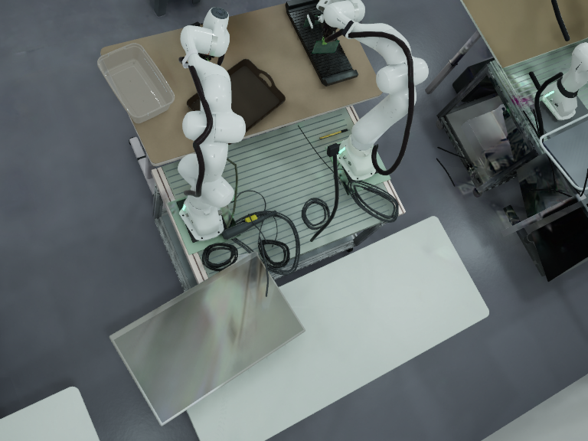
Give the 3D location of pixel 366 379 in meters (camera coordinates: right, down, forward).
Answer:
(0.324, 0.712, 2.781)

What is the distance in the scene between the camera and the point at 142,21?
12.975ft

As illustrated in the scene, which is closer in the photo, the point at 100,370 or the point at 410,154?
the point at 100,370

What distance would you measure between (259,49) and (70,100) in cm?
135.1

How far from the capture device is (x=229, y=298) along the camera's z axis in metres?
2.684

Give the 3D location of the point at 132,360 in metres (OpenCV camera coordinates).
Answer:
(-0.652, 0.566, 2.512)

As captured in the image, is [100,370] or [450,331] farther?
[100,370]

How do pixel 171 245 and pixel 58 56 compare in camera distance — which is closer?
pixel 171 245

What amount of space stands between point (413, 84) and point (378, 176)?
72.6 cm

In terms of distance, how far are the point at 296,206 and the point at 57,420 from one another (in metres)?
1.362

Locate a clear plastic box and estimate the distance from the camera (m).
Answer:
[125,61], 2.787 m

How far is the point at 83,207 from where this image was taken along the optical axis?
3.495m

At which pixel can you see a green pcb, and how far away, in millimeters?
(318,50), 2922 millimeters

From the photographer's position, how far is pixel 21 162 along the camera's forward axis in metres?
3.490

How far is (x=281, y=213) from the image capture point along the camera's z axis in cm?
289.4

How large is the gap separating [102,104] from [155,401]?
196.9cm

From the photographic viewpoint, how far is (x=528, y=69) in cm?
358.5

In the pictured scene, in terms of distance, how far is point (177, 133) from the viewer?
2752mm

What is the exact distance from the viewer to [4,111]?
355.9 cm
